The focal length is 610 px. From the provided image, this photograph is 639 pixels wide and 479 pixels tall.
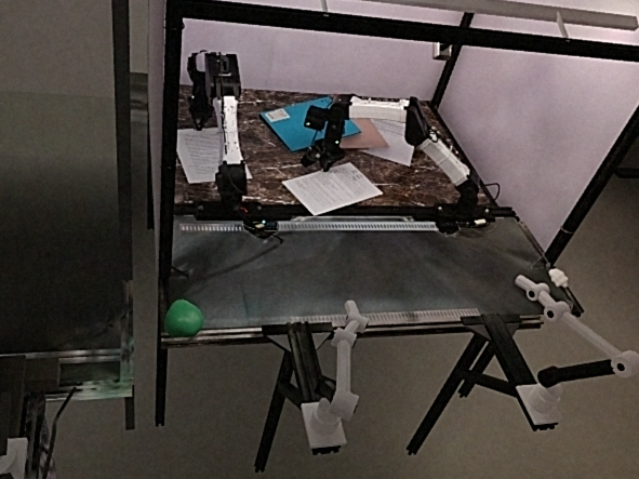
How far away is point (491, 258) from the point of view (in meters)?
1.964

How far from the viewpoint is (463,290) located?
1828 mm

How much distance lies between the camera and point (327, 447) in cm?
134.1

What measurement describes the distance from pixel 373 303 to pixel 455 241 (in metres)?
0.438

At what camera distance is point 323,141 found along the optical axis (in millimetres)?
2042

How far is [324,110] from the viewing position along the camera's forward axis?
199.2cm

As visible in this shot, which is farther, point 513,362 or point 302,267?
point 302,267

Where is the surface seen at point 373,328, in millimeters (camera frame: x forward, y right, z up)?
(1645, 146, -239)

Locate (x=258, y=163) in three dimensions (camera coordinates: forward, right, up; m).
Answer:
(2.096, -0.207, 0.257)

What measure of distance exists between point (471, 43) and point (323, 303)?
0.753 m

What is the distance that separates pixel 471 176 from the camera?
6.561 ft

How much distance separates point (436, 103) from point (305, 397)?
1697 mm

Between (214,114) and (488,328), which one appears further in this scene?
(214,114)

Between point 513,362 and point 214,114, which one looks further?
point 214,114

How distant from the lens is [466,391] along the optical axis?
247.8cm

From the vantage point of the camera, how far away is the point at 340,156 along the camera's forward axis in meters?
2.045

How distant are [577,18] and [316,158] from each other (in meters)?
0.874

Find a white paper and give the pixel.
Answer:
(350,180)
